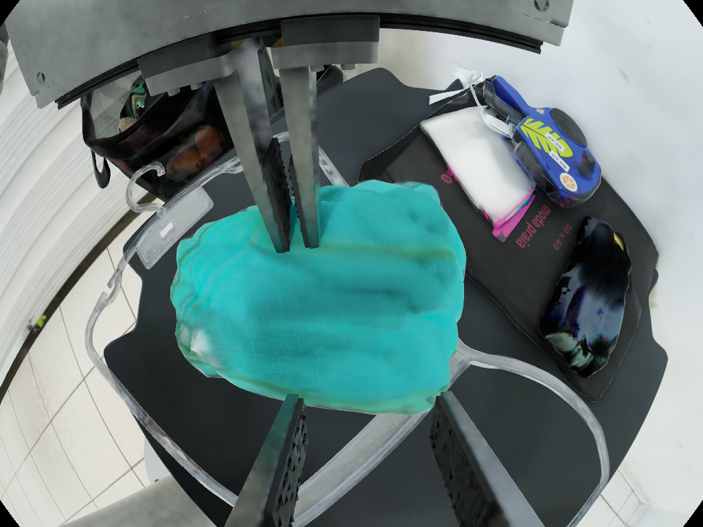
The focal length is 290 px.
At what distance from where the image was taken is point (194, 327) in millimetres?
130

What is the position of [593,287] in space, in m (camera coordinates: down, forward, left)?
(0.027, 0.250, -0.274)

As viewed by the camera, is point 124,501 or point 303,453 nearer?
point 303,453

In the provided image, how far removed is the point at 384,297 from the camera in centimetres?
12.8

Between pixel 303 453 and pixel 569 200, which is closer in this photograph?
pixel 303 453

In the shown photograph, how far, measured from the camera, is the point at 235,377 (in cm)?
12.1

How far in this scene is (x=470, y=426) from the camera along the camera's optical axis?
0.074 meters

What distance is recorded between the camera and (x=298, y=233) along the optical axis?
132 mm

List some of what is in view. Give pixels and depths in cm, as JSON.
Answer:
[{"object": "glossy black garment", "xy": [590, 291], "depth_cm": 24.9}, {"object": "clear plastic hanger", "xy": [165, 221], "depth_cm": 30.5}, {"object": "white label strip", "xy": [471, 77], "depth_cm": 31.4}, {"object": "blue price label gun", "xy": [574, 183], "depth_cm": 27.8}, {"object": "turquoise folded garment", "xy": [395, 256], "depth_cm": 13.3}]

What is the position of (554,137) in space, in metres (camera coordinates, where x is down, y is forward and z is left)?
(-0.168, 0.298, -0.270)

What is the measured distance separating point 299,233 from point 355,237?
0.085 feet

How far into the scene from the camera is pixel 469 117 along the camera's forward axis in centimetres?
34.5

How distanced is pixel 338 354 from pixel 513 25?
5.15 inches

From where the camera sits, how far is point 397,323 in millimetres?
125

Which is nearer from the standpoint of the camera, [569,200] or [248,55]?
[248,55]

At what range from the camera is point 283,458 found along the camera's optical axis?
0.064 meters

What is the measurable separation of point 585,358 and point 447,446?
0.894ft

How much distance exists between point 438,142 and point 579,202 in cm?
19.8
